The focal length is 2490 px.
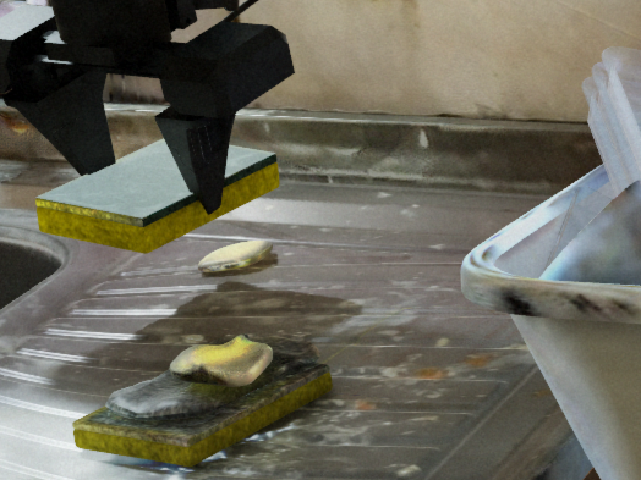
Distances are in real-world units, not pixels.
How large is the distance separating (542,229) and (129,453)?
21.8 cm

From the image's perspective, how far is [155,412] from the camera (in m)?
1.14

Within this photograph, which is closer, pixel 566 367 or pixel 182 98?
pixel 566 367

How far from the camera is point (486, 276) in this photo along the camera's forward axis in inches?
39.91

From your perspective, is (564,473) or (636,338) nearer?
(636,338)

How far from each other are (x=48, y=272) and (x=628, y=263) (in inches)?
22.28

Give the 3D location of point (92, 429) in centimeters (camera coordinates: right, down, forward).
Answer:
(-10.6, 8.8, 115.5)

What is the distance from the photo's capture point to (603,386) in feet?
3.34

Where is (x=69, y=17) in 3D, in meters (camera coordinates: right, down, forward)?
(-0.127, -0.113, 1.260)

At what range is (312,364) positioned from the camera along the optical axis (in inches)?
47.19

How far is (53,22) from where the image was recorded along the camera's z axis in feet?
4.36

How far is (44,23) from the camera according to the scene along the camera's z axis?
132.3cm

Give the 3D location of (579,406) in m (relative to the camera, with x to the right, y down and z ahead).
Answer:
(0.108, 0.069, 1.033)

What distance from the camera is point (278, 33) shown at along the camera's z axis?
124.8 centimetres

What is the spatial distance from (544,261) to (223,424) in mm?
168

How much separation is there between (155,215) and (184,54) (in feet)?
0.29

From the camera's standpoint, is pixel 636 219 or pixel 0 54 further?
pixel 0 54

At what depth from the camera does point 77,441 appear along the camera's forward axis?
1.16 meters

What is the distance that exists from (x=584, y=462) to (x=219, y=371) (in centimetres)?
18.1

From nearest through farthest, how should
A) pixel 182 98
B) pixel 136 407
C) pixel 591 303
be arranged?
pixel 591 303, pixel 136 407, pixel 182 98

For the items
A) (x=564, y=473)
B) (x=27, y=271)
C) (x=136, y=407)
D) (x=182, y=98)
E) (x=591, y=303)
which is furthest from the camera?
(x=27, y=271)

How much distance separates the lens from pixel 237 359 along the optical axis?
1.16 metres

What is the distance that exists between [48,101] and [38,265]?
0.667 ft
